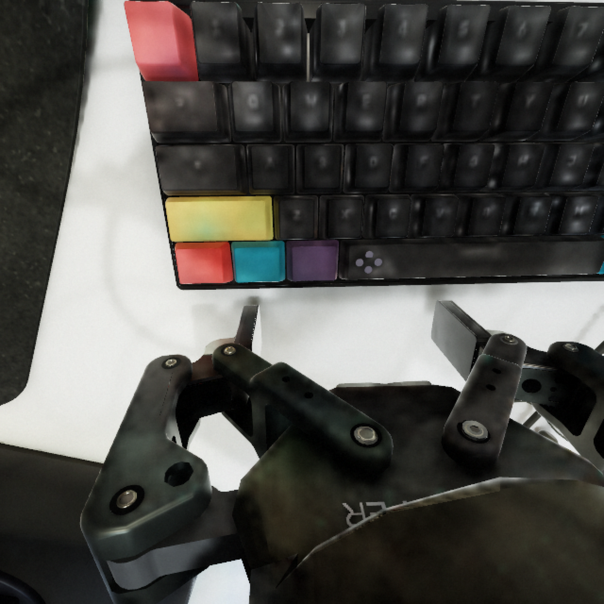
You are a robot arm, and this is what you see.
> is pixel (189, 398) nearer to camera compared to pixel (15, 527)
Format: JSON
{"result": true}
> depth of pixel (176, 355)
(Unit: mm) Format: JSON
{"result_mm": 110}
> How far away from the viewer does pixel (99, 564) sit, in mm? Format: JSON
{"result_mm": 63}
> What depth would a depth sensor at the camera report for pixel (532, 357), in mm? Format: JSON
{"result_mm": 116}
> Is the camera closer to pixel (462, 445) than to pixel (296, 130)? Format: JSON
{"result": true}
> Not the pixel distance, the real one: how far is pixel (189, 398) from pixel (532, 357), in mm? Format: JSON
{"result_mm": 120}
